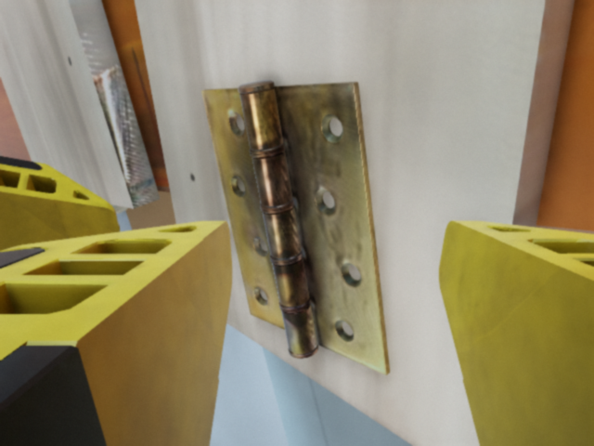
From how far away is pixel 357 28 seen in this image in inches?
5.43

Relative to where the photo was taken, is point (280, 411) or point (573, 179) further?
point (280, 411)

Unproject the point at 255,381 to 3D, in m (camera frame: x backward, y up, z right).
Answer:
(-1.756, -0.550, -0.143)

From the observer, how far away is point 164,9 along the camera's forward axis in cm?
19.8

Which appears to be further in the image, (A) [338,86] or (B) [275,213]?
(B) [275,213]

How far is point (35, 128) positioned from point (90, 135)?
9.9 centimetres

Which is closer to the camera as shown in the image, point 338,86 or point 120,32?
point 338,86

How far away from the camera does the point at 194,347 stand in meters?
0.071

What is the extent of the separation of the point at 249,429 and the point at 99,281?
1845 millimetres

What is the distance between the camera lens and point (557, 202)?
13.5 cm

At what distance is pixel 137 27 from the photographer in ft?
0.820

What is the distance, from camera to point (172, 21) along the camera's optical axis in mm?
198

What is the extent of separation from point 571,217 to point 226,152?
123mm

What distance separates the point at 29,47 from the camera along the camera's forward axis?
31.5 centimetres

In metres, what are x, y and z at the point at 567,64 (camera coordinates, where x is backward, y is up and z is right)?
(-0.121, 0.038, 0.065)

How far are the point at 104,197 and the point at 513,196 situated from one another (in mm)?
257

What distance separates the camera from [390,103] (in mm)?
139
